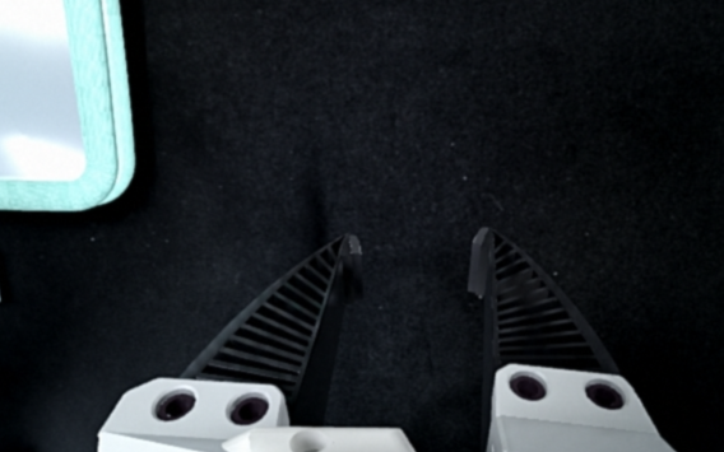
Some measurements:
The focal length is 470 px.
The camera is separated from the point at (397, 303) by 214 millimeters.
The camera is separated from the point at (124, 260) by 218 millimeters.
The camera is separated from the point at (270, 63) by 197 millimeters.
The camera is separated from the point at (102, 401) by 233 millimeters.
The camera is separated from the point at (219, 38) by 197 millimeters.
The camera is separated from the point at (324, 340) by 89 millimeters.
